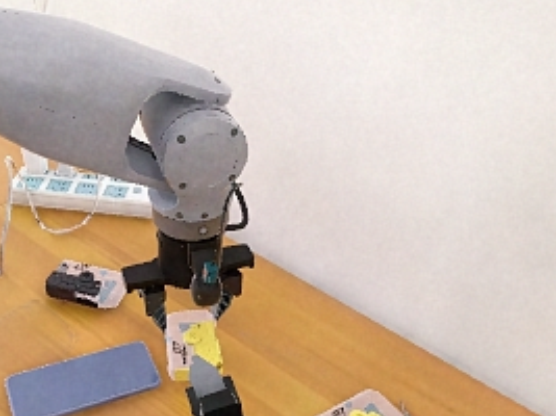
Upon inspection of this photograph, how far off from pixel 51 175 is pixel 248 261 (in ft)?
1.44

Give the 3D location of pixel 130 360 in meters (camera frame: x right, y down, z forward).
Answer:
(-0.172, 0.180, 0.701)

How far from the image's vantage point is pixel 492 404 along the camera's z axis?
2.323 feet

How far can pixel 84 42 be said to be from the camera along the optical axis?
482 millimetres

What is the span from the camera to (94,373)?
0.68 metres

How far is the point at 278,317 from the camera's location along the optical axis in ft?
2.62

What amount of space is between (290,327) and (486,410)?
25.7 cm

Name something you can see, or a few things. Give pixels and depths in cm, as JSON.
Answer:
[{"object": "mobile phone", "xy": [82, 373], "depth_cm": 68.0}]

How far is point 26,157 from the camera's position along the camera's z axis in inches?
37.19

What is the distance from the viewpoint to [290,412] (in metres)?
0.67

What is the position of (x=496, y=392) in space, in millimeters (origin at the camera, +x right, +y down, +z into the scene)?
(265, 225, 725)

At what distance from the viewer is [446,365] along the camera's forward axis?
75.4 centimetres

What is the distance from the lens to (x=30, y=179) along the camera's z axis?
950 millimetres

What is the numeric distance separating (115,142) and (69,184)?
47.6cm
